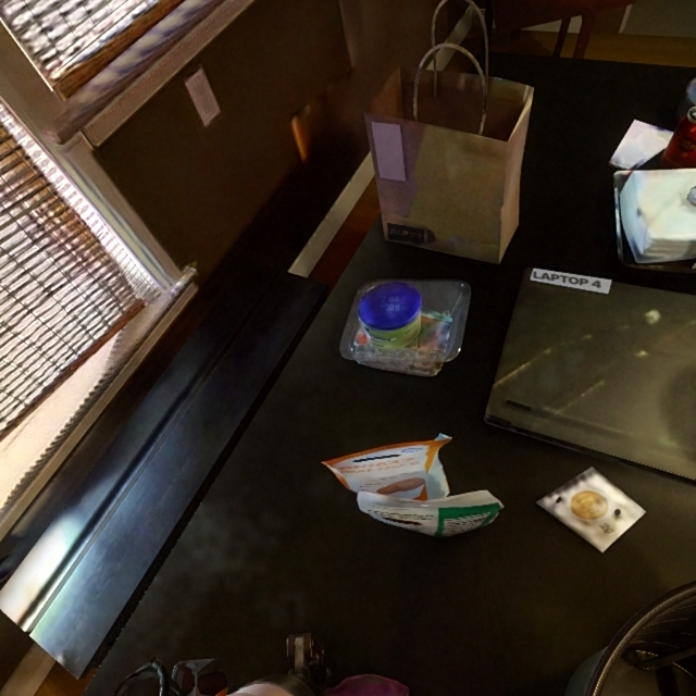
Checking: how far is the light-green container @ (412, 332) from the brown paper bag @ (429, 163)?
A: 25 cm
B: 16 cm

A

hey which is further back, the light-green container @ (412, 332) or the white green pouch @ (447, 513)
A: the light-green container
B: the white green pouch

A

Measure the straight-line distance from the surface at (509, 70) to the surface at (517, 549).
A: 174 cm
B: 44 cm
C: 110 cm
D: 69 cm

C

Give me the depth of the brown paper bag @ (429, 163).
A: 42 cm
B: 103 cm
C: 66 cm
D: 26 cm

C

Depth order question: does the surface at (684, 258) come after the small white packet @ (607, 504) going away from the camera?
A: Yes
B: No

A

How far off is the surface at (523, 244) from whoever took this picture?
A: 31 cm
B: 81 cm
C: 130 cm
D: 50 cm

B

